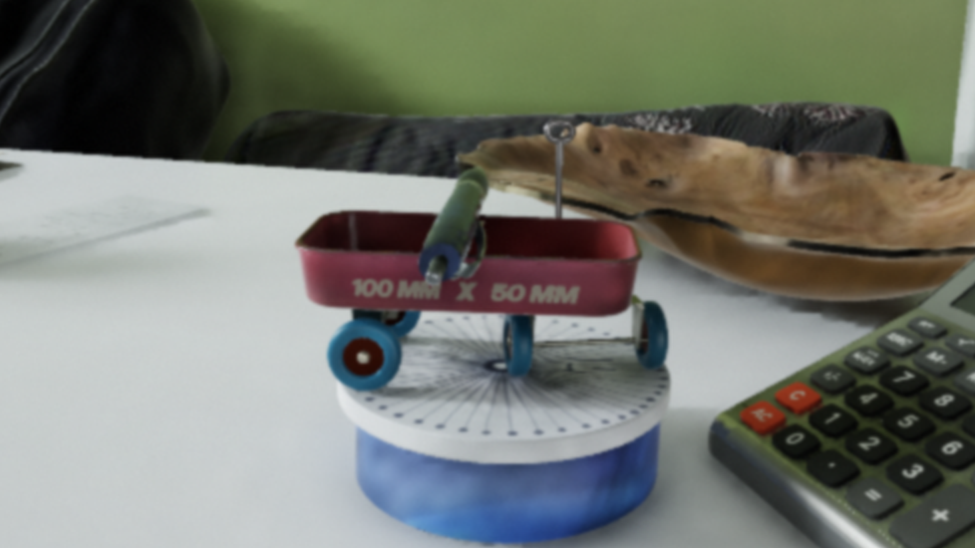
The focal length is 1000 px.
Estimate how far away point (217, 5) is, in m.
1.379
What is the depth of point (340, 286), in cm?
28.0
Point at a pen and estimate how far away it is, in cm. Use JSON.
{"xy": [468, 225], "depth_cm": 27.5}
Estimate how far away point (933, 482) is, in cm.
26.8
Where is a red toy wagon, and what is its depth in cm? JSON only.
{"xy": [356, 255], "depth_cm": 27.6}
